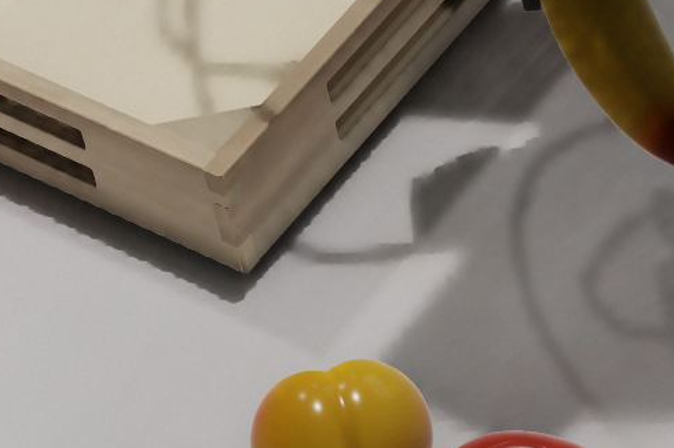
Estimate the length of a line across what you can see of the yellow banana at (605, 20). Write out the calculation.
Actual size ~ 3.5 cm
Opposite edges: (555, 39), (650, 4)
Apparent size = sqrt((650 - 555)**2 + (39 - 4)**2) = 101 px
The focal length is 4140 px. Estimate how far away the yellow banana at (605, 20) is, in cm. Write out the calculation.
Distance = focal length * actual size / apparent size = 4140 * 3.5 / 101 = 143.5 cm
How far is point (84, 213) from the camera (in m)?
1.507
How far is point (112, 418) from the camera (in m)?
1.441
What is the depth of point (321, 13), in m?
1.554
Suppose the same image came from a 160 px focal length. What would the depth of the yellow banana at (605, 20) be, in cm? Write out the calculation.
Distance = focal length * actual size / apparent size = 160 * 3.5 / 101 = 5.5 cm
